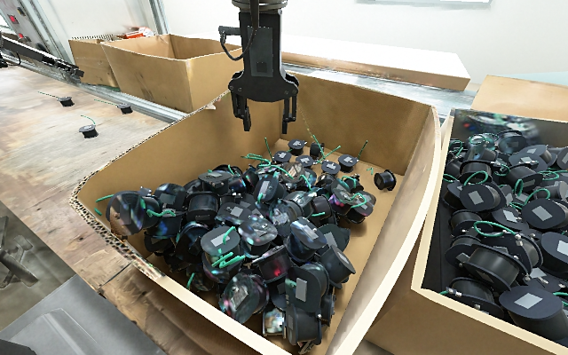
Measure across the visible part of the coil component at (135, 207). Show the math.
True size ≈ 3.5 cm
Edge pixels: (128, 193), (146, 229)
Size in pixels = √((146 − 128)² + (229 − 193)²) = 40 px
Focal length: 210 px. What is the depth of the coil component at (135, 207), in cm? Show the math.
Distance = focal length × true size ÷ size in pixels = 210 × 3.5 ÷ 40 = 18.4 cm
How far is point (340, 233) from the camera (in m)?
0.24
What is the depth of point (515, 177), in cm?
27.3
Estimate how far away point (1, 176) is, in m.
0.44
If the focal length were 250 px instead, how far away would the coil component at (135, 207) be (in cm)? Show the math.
Distance = focal length × true size ÷ size in pixels = 250 × 3.5 ÷ 40 = 21.9 cm
